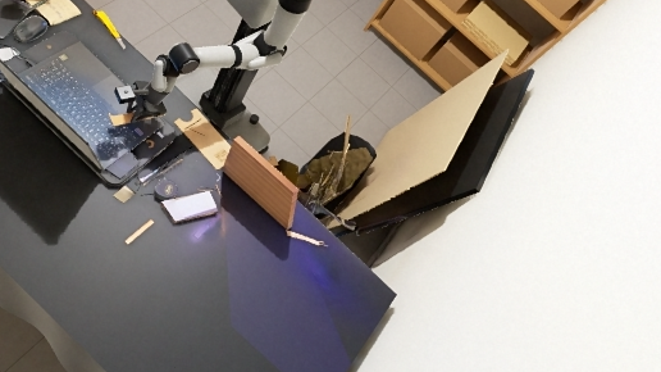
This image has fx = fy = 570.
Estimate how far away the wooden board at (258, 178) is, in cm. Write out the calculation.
True size ≈ 24.9 cm
Endpoints: (229, 151), (294, 211)
Size in the image = √((294 - 229)² + (211 - 151)²) = 88 px
Depth = focal length · true size / size in the image = 570 · 24.9 / 88 = 161.3 cm
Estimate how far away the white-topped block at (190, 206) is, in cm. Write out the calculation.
True size ≈ 13.4 cm
Endpoints: (166, 212), (213, 202)
Size in the image = √((213 - 166)² + (212 - 202)²) = 48 px
Depth = focal length · true size / size in the image = 570 · 13.4 / 48 = 159.1 cm
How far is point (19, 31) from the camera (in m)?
1.630
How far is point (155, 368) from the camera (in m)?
1.363
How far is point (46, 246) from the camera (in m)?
1.402
